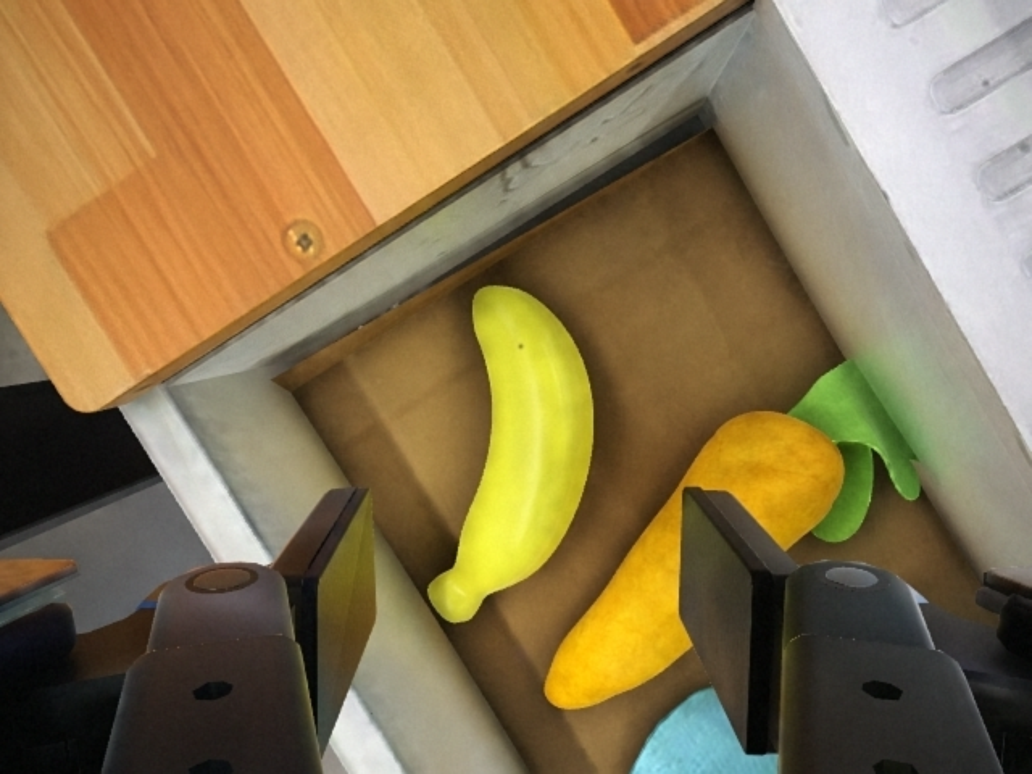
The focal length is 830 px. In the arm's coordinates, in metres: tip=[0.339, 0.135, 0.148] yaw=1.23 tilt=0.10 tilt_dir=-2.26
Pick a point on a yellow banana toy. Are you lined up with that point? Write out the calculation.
Yellow banana toy: at (531, 526)
Where the gripper would land: (552, 450)
Gap right in the picture: about -0.006 m
Gap up in the picture: about -0.020 m
Picture right, in the arm's axes = (cos(yaw), sin(yaw)) = (cos(1.23), sin(1.23)) = (0.334, 0.942)
Picture up, in the arm's axes = (-sin(yaw), cos(yaw)) = (-0.942, 0.334)
Move = gap right * picture right + gap up * picture up = -0.006 * (0.334, 0.942) + (-0.020) * (-0.942, 0.334) = (0.017, -0.012) m
Goal = tip + move = (0.339, 0.135) + (0.017, -0.012) = (0.356, 0.123) m
Length of the move = sqrt(0.017^2 + (-0.012)^2) = 0.021 m
Lined up (within 0.02 m)? 0.021 >= 0.02, so no
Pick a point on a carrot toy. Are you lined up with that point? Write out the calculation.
Carrot toy: at (807, 460)
Where the gripper would land: (552, 450)
Gap right in the picture: about 0.066 m
Gap up in the picture: about -0.002 m
Picture right, in the arm's axes = (cos(yaw), sin(yaw)) = (cos(1.23), sin(1.23)) = (0.334, 0.942)
Picture up, in the arm's axes = (-sin(yaw), cos(yaw)) = (-0.942, 0.334)
Move = gap right * picture right + gap up * picture up = 0.066 * (0.334, 0.942) + (-0.002) * (-0.942, 0.334) = (0.024, 0.062) m
Goal = tip + move = (0.339, 0.135) + (0.024, 0.062) = (0.363, 0.197) m
Length of the move = sqrt(0.024^2 + 0.062^2) = 0.066 m
Lined up (within 0.02 m)? 0.066 >= 0.02, so no
